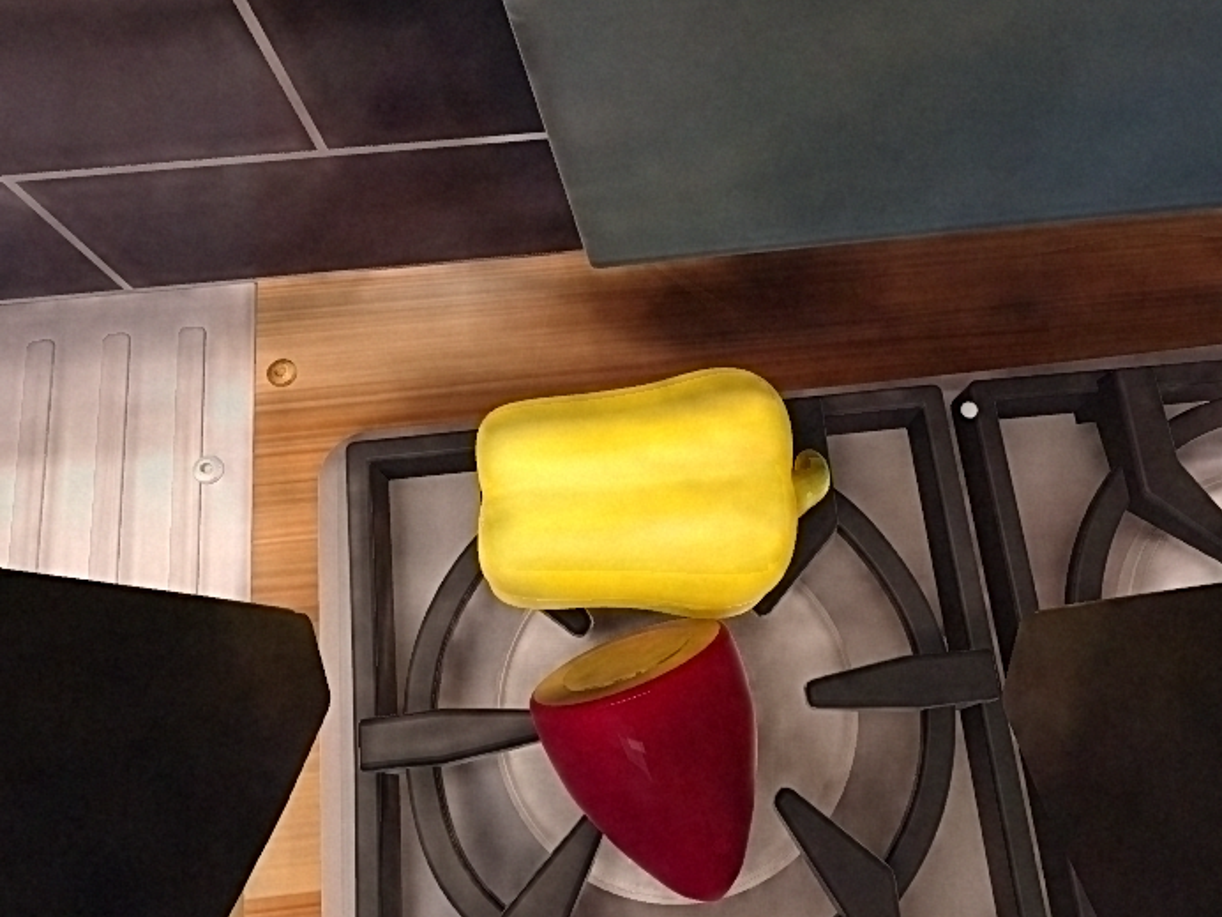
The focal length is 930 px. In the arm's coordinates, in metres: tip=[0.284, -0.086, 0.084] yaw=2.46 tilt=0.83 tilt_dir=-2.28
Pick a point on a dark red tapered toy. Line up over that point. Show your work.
Dark red tapered toy: at (657, 700)
Going straight down, the gripper lands at: (663, 695)
Offset right in the image ≈ -0.001 m
Offset up in the image ≈ -0.001 m
Image right, in the arm's axes = (cos(yaw), sin(yaw)) = (cos(2.46), sin(2.46)) = (-0.777, 0.630)
Image up, in the arm's axes = (-sin(yaw), cos(yaw)) = (-0.630, -0.777)
Move = offset right · image right + offset up · image up = -0.001 · (-0.777, 0.630) + (-0.001) · (-0.630, -0.777) = (0.001, 0.000) m
New position = tip + move = (0.284, -0.086) + (0.001, 0.000) = (0.285, -0.086) m
Length of the move = √(0.001² + 0.000²) = 0.001 m
Lined up before moving (within 0.02 m)? 0.001 < 0.02, so yes
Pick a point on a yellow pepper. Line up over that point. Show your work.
Yellow pepper: at (719, 486)
Going straight down, the gripper lands at: (663, 695)
Offset right in the image ≈ 0.009 m
Offset up in the image ≈ 0.033 m
Image right, in the arm's axes = (cos(yaw), sin(yaw)) = (cos(2.46), sin(2.46)) = (-0.777, 0.630)
Image up, in the arm's axes = (-sin(yaw), cos(yaw)) = (-0.630, -0.777)
Move = offset right · image right + offset up · image up = 0.009 · (-0.777, 0.630) + 0.033 · (-0.630, -0.777) = (-0.028, -0.020) m
New position = tip + move = (0.284, -0.086) + (-0.028, -0.020) = (0.256, -0.106) m
Length of the move = √((-0.028)² + (-0.020)²) = 0.034 m
Lined up before moving (within 0.02 m)? 0.034 ≥ 0.02, so no
